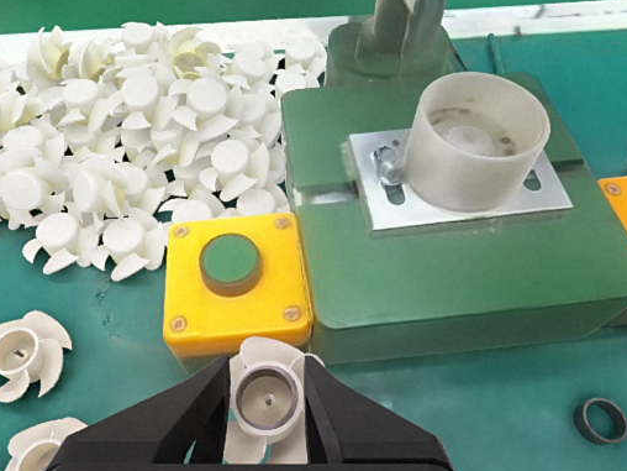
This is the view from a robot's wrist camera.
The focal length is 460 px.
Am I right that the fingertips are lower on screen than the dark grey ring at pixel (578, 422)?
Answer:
No
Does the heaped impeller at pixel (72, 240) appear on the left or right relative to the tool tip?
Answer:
Left
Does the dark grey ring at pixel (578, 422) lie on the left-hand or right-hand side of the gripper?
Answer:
Right
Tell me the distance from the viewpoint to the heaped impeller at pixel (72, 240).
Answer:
Around 27.6 cm
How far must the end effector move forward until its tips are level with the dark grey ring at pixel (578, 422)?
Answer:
Around 5.7 cm
